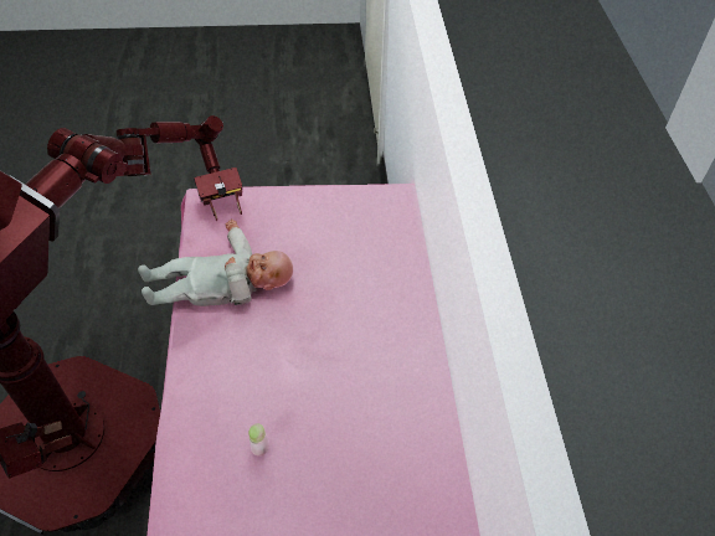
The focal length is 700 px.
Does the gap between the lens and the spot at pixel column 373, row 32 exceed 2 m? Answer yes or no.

Yes.

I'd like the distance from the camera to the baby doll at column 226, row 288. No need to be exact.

Depth: 2.1 m.

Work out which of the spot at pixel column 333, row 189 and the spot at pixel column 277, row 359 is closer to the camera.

Should be the spot at pixel column 277, row 359.

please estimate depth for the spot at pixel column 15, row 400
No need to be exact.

About 2.1 m.

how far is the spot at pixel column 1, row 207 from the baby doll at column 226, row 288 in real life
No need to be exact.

It's about 0.8 m.

